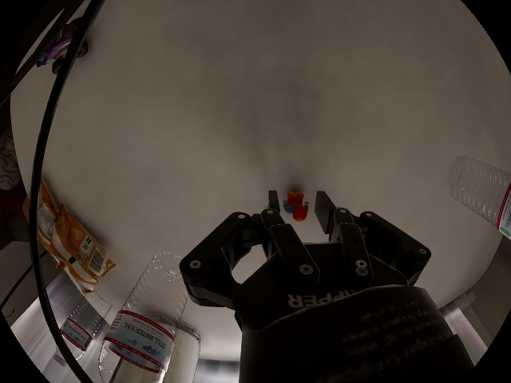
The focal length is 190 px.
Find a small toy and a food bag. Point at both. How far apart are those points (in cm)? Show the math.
Small toy: pixel (298, 213), depth ≈ 15.4 cm
Food bag: pixel (81, 248), depth ≈ 19.3 cm
Offset in the image plane ≈ 29.8 cm
Depth offset = 19.3 - 15.4 = 3.9 cm
Straight-line distance = √(offset in the image plane² + depth offset²) = √(29.8² + 3.9²) = 30.1 cm
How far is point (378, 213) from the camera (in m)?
0.19
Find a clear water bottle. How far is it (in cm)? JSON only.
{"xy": [473, 191], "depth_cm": 11.8}
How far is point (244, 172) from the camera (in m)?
0.18
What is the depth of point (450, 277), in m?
0.24
